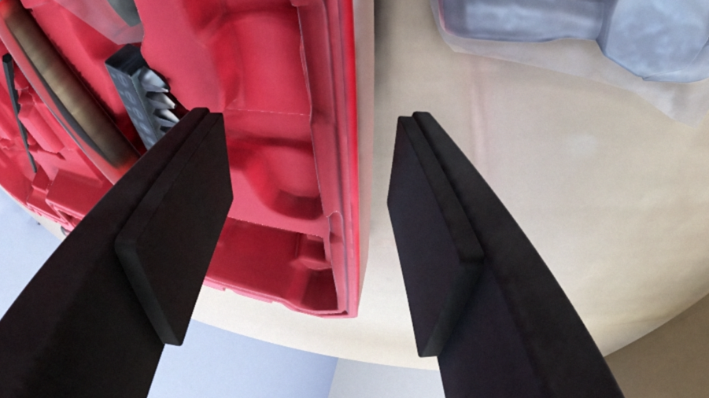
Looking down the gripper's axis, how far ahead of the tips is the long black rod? 2.0 inches
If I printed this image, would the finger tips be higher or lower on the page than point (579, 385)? higher
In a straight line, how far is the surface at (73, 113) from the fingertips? 3.3 inches
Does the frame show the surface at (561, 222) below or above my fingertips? below
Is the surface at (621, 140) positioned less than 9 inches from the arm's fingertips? yes
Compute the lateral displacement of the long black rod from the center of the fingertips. left: 5.8 inches
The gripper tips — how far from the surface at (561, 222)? 5.1 inches
